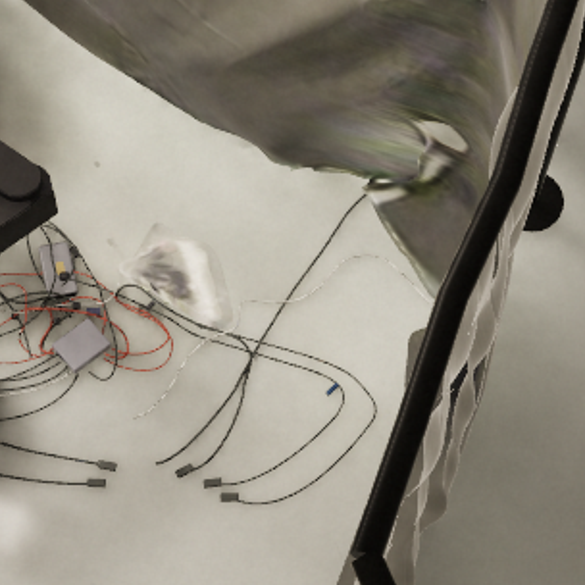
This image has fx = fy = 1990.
Q: I'd like to know the width of the clear bag located at (197, 285). In meters, please.
A: 0.15 m
Q: The clear bag located at (197, 285) is how far from the camera in meters?
A: 4.05 m
Q: Measure longest side of the clear bag located at (197, 285). In meters, please.
A: 0.22 m
